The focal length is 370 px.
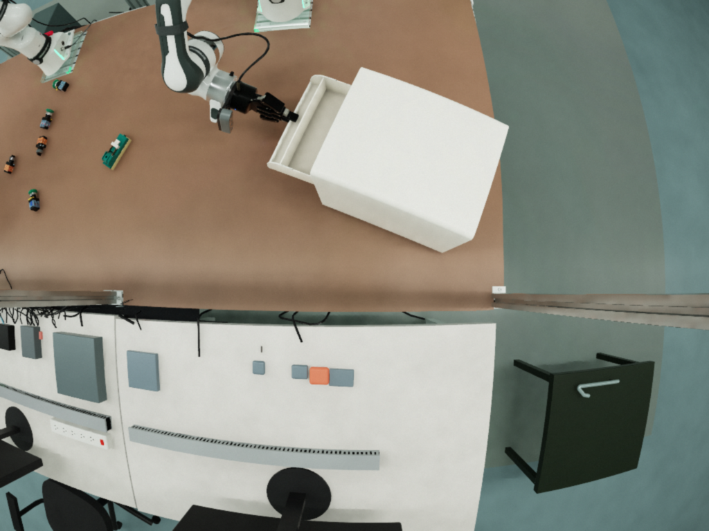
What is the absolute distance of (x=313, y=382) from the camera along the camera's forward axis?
97.2cm

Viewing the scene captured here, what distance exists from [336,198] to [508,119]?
4.742 ft

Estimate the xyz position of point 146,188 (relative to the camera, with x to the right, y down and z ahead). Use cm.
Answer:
(-66.3, -24.6, 102.6)

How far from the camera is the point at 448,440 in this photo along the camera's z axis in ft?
3.197

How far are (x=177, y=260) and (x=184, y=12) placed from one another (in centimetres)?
69.2

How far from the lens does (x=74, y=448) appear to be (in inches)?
38.56

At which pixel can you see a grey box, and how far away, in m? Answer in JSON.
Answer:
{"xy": [86, 355], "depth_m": 0.953}

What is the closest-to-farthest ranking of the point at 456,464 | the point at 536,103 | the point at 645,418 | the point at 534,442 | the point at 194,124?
the point at 456,464, the point at 194,124, the point at 645,418, the point at 534,442, the point at 536,103

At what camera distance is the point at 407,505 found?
0.961 metres

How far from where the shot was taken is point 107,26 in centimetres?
108.0

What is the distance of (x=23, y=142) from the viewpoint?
3.450 ft

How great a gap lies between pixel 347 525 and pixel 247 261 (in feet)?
2.583

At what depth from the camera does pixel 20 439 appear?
3.178ft

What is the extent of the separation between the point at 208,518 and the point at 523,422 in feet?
5.199

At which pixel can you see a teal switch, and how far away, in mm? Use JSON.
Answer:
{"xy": [108, 160], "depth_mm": 990}

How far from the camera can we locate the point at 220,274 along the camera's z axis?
39.61 inches

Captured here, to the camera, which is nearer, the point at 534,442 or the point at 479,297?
the point at 479,297

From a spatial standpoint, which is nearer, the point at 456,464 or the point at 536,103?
the point at 456,464

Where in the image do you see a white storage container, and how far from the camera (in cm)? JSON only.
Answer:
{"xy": [441, 157], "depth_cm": 72.7}

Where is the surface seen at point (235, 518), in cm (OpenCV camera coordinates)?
(-32.6, 69.3, 80.2)
